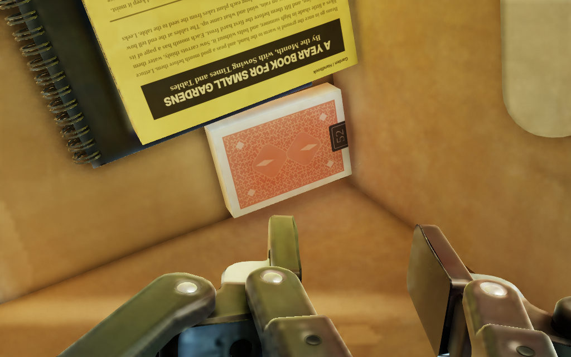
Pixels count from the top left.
**Question:** How far off is the spiral notebook at 92,95 from whoever took this picture?
A) 324 mm
B) 683 mm
**Answer:** A

**Question:** closest to cam between the point at 485,316 and the point at 432,129?
A) the point at 432,129
B) the point at 485,316
**Answer:** B

**Question:** How far from the camera would you say the point at 124,50 is?
A) 153 mm
B) 293 mm
C) 1077 mm
D) 562 mm
**Answer:** B

**Question:** Of the point at 134,103 and the point at 424,241, is the latter farther from the camera?
A) No
B) Yes
**Answer:** A

